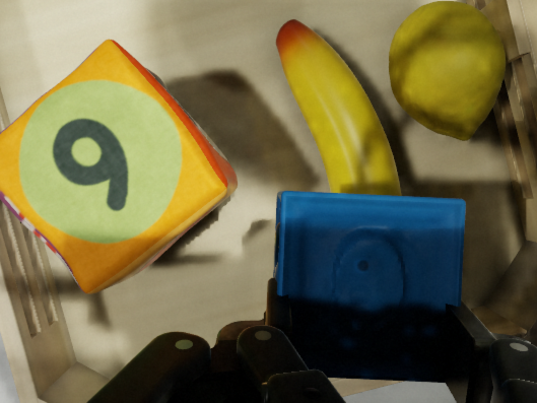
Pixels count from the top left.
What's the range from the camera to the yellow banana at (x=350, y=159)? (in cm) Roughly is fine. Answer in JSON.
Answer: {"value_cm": 24}
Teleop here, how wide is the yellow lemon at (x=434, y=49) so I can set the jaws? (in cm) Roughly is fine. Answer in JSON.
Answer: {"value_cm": 5}
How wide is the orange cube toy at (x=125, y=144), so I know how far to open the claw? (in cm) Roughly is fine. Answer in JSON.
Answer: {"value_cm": 8}
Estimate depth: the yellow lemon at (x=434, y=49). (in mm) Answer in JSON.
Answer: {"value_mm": 222}
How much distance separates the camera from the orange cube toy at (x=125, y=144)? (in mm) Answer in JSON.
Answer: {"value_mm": 200}
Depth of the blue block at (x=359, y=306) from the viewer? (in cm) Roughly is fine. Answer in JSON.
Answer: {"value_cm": 15}
